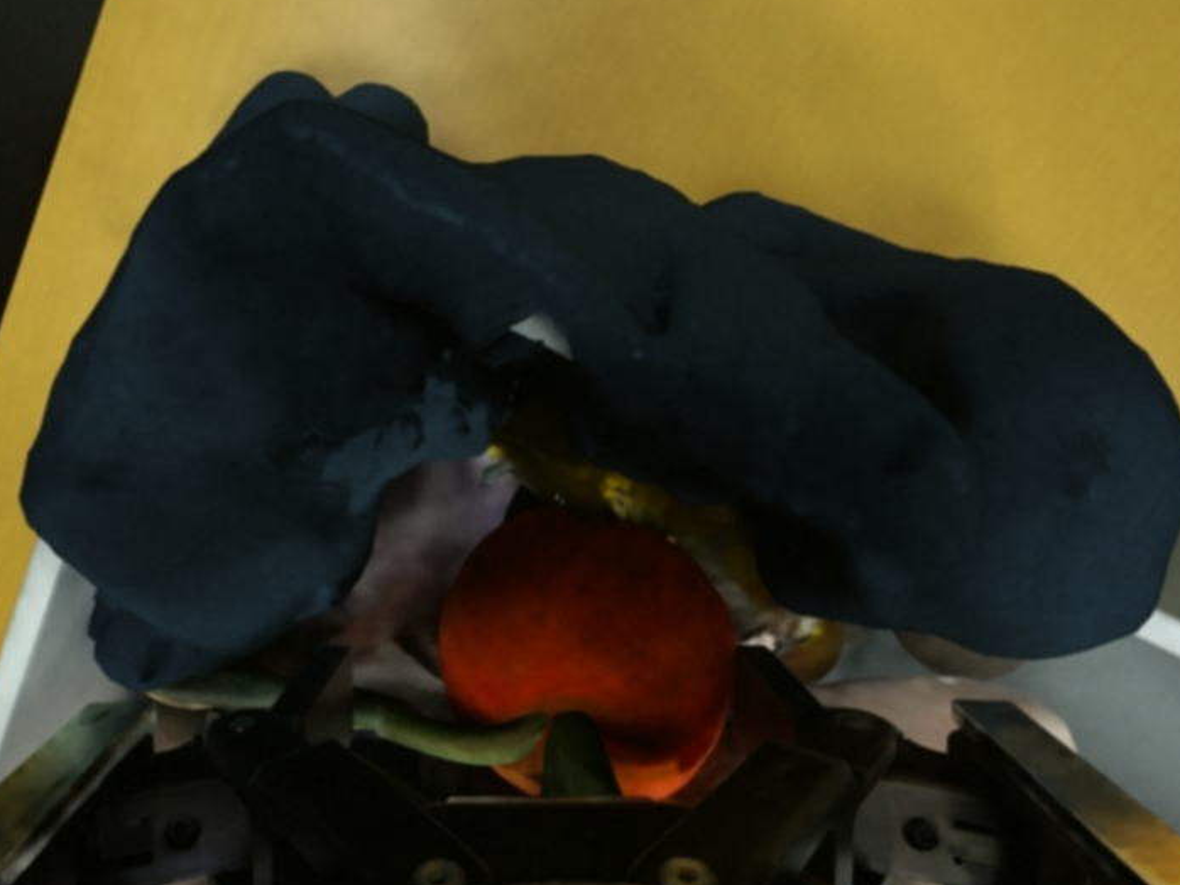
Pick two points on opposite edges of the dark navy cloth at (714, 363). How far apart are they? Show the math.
Real span ~ 20.9 cm
Edge pixels: (50, 387), (1142, 348)
Apparent span = sqrt((1142 - 50)**2 + (387 - 348)**2) = 1093 px
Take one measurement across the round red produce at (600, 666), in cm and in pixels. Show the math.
Real span ~ 6.9 cm
Edge pixels: (443, 606), (726, 714)
Apparent span = sqrt((726 - 443)**2 + (714 - 606)**2) = 303 px
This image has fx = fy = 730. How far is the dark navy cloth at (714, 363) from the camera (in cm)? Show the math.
Depth = focal length * real span / apparent span = 730 * 20.9 / 1093 = 14.0 cm
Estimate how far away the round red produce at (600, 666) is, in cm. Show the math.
Depth = focal length * real span / apparent span = 730 * 6.9 / 303 = 16.6 cm
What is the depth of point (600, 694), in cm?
15.0
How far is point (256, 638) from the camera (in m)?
0.187
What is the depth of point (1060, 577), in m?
0.138
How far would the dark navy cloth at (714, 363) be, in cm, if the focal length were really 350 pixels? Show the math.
Depth = focal length * real span / apparent span = 350 * 20.9 / 1093 = 6.7 cm
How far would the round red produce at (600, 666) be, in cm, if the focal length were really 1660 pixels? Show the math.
Depth = focal length * real span / apparent span = 1660 * 6.9 / 303 = 37.8 cm
